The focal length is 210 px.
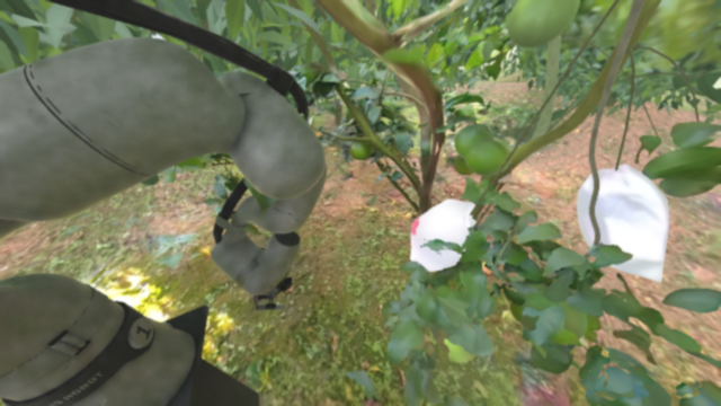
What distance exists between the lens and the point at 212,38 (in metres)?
0.235

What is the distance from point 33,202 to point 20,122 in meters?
0.064

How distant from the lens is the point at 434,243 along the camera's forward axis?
261 millimetres

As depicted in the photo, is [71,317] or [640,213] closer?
[71,317]

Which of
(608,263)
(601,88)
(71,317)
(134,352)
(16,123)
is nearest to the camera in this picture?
(16,123)

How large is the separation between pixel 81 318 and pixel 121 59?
0.297 m

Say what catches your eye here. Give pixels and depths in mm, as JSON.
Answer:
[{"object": "tree trunk", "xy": [419, 91], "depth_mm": 409}]

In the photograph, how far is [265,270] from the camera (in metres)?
0.517

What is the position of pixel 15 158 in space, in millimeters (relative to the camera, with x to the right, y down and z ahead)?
(-249, -32, 155)

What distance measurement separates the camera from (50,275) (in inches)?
9.84

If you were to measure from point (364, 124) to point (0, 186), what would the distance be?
0.522m

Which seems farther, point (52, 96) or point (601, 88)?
point (601, 88)

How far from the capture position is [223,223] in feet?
1.563

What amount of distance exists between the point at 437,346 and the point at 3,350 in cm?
43.8

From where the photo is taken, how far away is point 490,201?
0.812 ft

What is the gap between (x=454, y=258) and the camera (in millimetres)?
266

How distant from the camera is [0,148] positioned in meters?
0.151

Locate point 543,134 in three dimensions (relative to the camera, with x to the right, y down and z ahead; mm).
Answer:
(452, -168, 530)
